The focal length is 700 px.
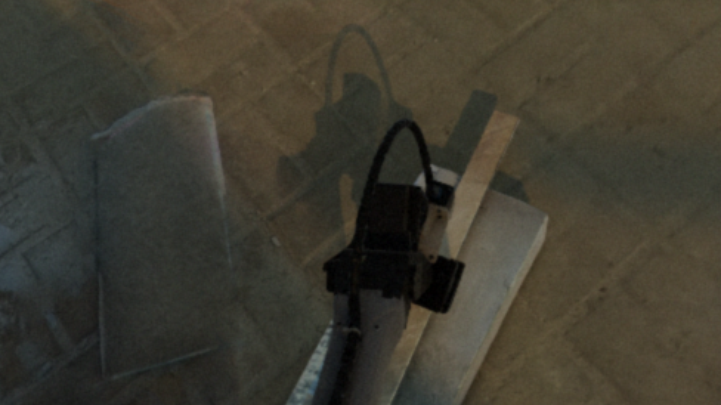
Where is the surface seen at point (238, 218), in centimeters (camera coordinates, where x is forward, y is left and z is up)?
(113.9, 18.9, -2.3)

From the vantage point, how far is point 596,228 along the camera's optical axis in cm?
102.2

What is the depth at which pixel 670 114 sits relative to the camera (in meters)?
1.090

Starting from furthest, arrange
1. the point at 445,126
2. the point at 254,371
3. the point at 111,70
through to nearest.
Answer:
the point at 111,70 → the point at 445,126 → the point at 254,371

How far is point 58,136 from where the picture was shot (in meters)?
1.275

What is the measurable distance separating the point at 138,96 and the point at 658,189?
0.898m

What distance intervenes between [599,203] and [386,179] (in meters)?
0.333

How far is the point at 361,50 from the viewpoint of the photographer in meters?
1.257

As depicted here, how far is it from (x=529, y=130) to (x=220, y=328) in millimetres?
563

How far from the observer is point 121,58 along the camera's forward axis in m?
1.342

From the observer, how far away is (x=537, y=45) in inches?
47.17

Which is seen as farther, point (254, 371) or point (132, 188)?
point (132, 188)

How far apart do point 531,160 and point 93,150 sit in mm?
736

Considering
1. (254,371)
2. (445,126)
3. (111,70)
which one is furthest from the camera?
(111,70)

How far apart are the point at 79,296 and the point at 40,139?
0.324 m

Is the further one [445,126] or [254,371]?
[445,126]

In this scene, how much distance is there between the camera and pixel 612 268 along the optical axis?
990 mm

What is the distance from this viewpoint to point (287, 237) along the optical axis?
1.109 meters

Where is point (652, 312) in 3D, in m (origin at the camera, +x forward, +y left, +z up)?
(0.951, -0.406, -0.154)

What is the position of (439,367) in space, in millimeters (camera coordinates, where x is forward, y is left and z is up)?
(903, -102, -209)

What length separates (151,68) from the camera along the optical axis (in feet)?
4.319

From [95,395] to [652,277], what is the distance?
799 mm
